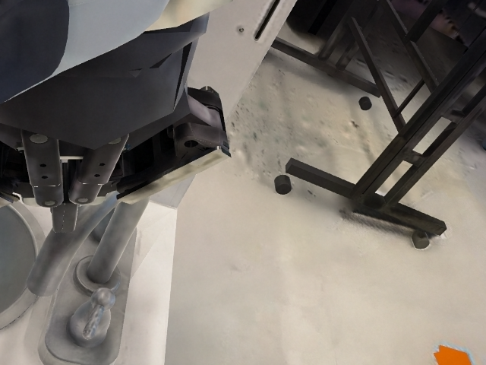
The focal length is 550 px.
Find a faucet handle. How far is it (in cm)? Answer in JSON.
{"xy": [95, 316], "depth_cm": 37.5}
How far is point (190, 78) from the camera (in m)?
0.470
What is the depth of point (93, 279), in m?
0.439
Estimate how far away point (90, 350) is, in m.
0.407
